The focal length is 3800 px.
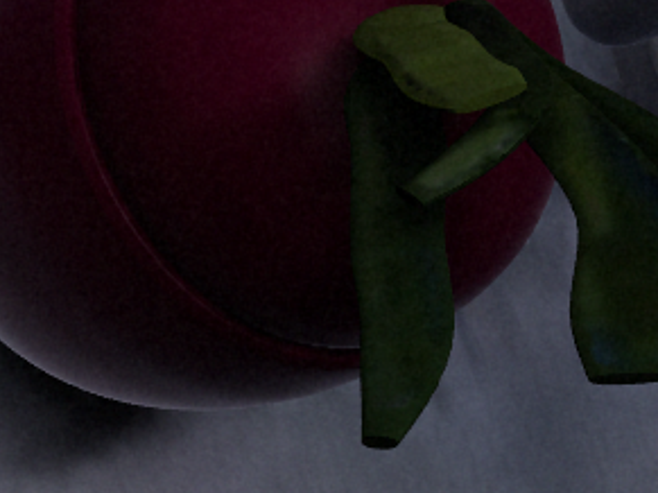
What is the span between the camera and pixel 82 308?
0.34m

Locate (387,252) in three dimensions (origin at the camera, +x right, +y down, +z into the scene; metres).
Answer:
(0.005, 0.000, 0.294)

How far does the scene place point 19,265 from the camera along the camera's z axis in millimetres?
341

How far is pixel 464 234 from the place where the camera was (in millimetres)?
333

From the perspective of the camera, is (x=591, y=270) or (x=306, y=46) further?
(x=306, y=46)

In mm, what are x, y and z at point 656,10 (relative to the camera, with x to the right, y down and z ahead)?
(32, -23, 371)

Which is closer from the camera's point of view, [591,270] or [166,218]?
[591,270]

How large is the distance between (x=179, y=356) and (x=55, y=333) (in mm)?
13

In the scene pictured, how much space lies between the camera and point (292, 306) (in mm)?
331

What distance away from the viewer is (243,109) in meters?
0.32

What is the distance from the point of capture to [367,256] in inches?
11.59

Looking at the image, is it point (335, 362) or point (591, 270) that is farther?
point (335, 362)

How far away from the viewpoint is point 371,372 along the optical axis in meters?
0.28

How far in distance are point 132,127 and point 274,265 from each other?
17mm

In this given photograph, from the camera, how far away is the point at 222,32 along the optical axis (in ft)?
1.06

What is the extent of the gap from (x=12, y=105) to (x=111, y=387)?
0.03 meters

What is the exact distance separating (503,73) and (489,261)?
0.04 m
